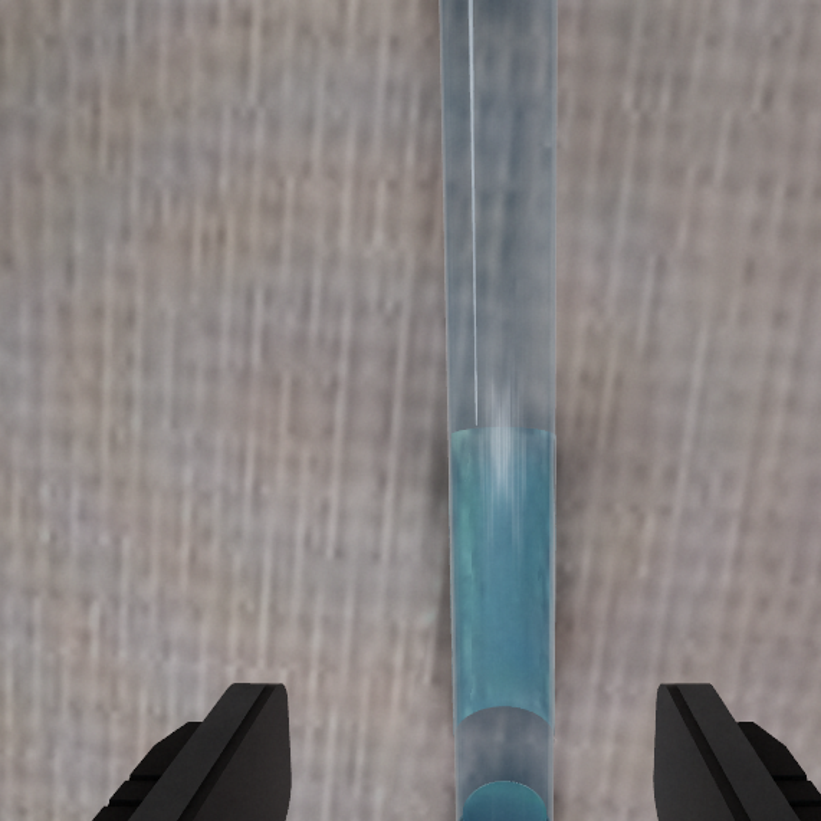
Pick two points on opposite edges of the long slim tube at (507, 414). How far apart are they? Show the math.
Real size ≈ 2.6 cm
Edge pixels: (447, 414), (555, 414)
Size in the image = 555 - 447 = 108 px
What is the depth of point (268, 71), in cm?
16.3
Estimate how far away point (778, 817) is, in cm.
6.4
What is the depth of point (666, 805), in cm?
8.7
